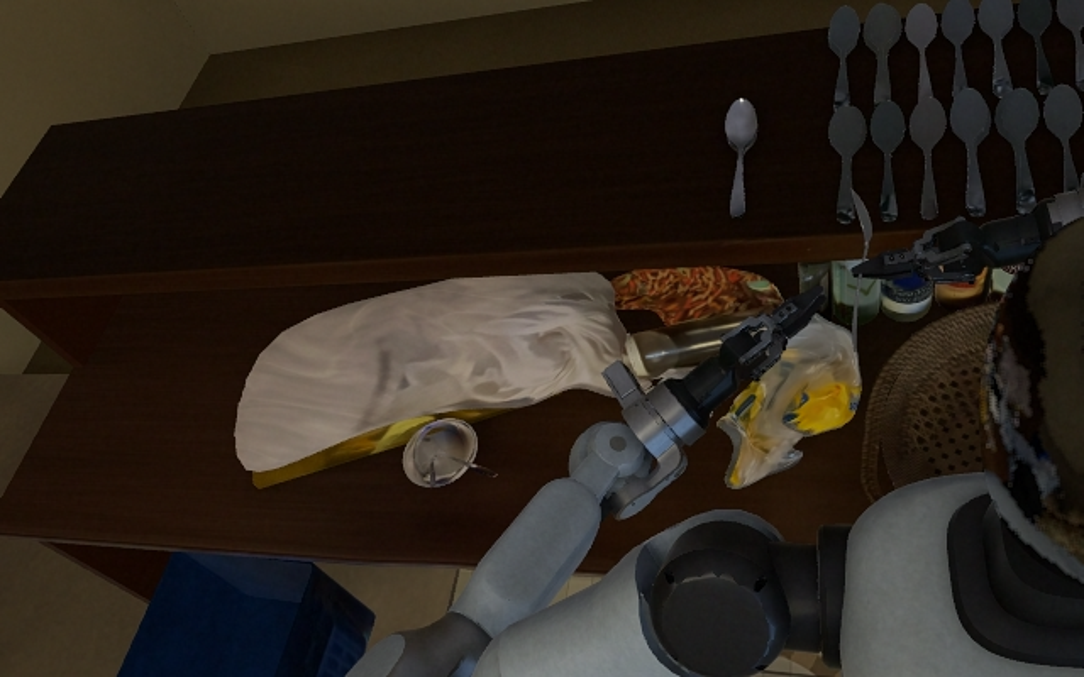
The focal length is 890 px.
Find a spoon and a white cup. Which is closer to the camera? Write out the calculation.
Spoon: pixel (849, 22), depth ≈ 131.9 cm
White cup: pixel (459, 432), depth ≈ 149.4 cm
Depths: 131.9 < 149.4
Closer to the camera: spoon
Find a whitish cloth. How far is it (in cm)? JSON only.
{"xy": [454, 329], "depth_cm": 143.7}
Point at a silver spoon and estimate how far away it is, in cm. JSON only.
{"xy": [741, 109], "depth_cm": 125.8}
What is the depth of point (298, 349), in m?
1.56
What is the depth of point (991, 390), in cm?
41.5
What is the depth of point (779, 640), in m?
0.62
